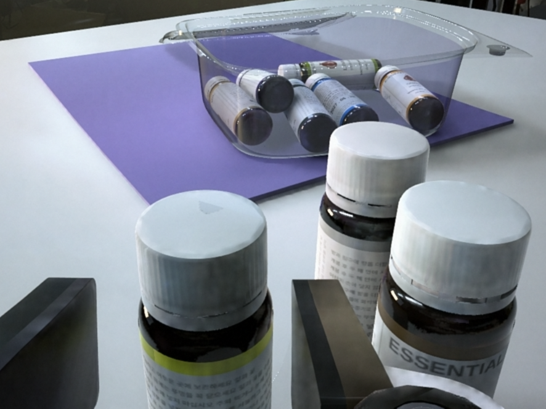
- Determine the axial distance between the fingertips and the clear plastic box located at (272, 128). Use centimeters.
- approx. 21.3 cm
- Which way must you shift to be aligned with the clear plastic box located at (272, 128): left or right?
- right
- How much lateral travel brings the tool tip in line with the surface at (394, 330) in centimeters?
- right 3.4 cm
- Robot, how far forward along the gripper's pointing direction is the surface at (394, 330) from your fingertips in centimeters?
- approx. 0.7 cm
